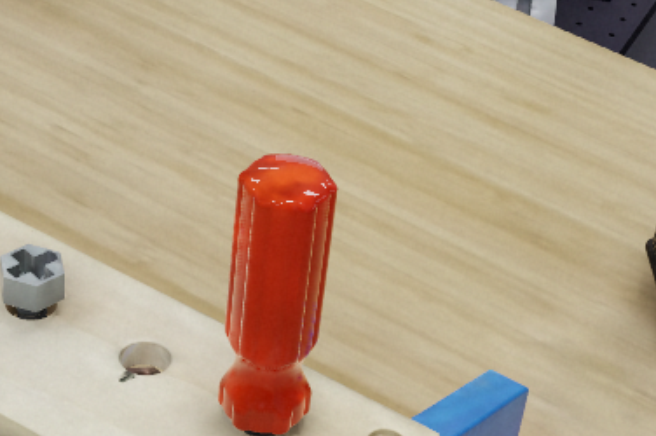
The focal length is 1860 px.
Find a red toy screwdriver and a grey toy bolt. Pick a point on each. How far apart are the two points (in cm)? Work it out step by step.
Red toy screwdriver: at (273, 388), depth ≈ 50.0 cm
Grey toy bolt: at (37, 269), depth ≈ 54.3 cm
Offset across the image ≈ 7.8 cm
Depth offset = 54.3 - 50.0 = 4.3 cm
Total distance = √(offset across the image² + depth offset²) = √(7.8² + 4.3²) = 8.9 cm
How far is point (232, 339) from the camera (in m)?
0.494
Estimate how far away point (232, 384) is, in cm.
50.5
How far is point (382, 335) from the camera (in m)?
0.739
